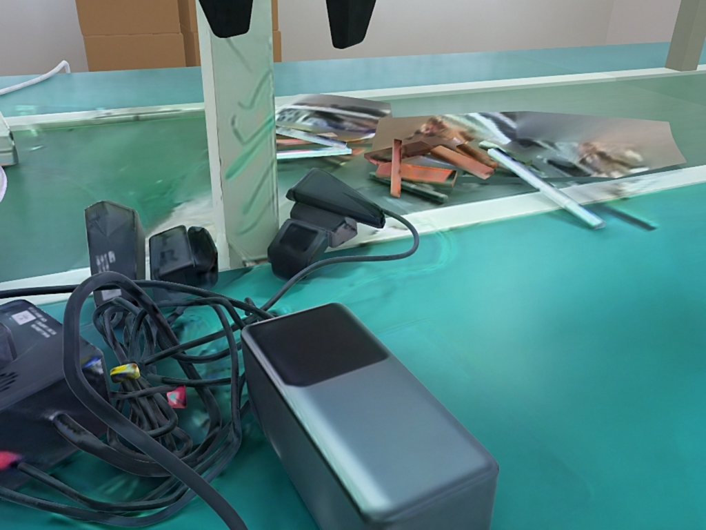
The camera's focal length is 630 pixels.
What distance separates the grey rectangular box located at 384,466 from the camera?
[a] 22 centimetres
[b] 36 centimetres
a
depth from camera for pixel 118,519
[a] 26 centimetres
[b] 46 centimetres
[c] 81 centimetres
a
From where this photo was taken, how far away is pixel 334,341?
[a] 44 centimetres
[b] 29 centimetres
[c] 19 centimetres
b
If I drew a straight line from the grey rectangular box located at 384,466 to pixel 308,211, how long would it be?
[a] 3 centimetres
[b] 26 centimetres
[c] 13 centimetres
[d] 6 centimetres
b
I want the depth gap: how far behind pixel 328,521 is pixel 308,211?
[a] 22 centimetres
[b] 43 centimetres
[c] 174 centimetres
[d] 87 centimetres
a
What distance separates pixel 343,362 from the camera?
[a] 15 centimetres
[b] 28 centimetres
b
